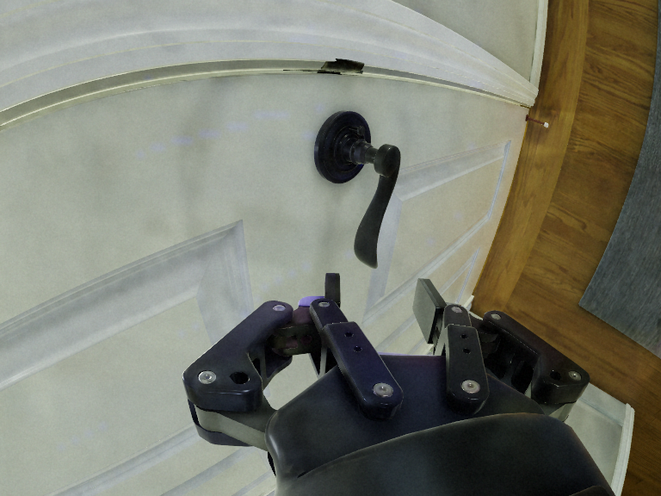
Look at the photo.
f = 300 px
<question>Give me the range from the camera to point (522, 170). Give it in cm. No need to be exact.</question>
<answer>Looks like 87cm.</answer>
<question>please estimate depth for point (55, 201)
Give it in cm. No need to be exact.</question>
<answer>Depth: 11cm.</answer>
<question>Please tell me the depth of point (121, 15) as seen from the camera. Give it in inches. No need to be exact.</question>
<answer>Approximately 3in.</answer>
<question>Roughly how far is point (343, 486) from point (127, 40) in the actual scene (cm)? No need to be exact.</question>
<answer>Around 18cm, point to point.</answer>
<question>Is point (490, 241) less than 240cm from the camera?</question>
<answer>yes</answer>
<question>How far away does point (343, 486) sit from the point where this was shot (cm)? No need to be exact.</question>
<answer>Around 3cm.</answer>
